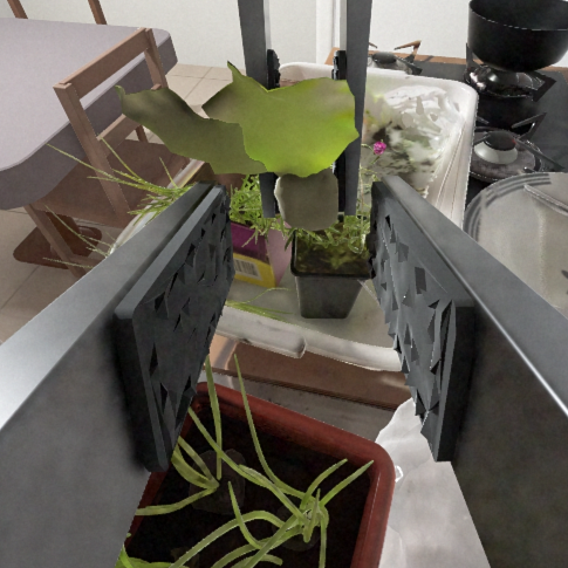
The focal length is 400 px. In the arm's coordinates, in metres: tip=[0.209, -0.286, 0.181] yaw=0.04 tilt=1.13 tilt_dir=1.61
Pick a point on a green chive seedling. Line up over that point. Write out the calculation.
Green chive seedling: pixel (299, 532)
Going straight down, the gripper lands at: (310, 471)
Error right in the image ≈ -0.007 m
Error up in the image ≈ -0.033 m
Image right, in the arm's axes = (cos(yaw), sin(yaw)) = (cos(0.04), sin(0.04)) = (0.999, 0.040)
Image up, in the arm's axes = (-sin(yaw), cos(yaw)) = (-0.040, 0.999)
Move = error right · image right + error up · image up = -0.007 · (0.999, 0.040) + (-0.033) · (-0.040, 0.999) = (-0.006, -0.033) m
Target = tip + move = (0.209, -0.286) + (-0.006, -0.033) = (0.203, -0.319) m
Distance to move = √((-0.006)² + (-0.033)²) = 0.034 m
Lined up before the move (within 0.02 m)? 0.034 ≥ 0.02, so no
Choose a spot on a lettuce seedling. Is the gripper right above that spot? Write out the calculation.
Lettuce seedling: pixel (322, 121)
Going straight down, the gripper lands at: (310, 471)
Error right in the image ≈ 0.006 m
Error up in the image ≈ 0.021 m
Image right, in the arm's axes = (cos(yaw), sin(yaw)) = (cos(0.04), sin(0.04)) = (0.999, 0.040)
Image up, in the arm's axes = (-sin(yaw), cos(yaw)) = (-0.040, 0.999)
Move = error right · image right + error up · image up = 0.006 · (0.999, 0.040) + 0.021 · (-0.040, 0.999) = (0.005, 0.021) m
Target = tip + move = (0.209, -0.286) + (0.005, 0.021) = (0.214, -0.265) m
Distance to move = √(0.005² + 0.021²) = 0.022 m
Lined up (within 0.02 m)? 0.022 ≥ 0.02, so no
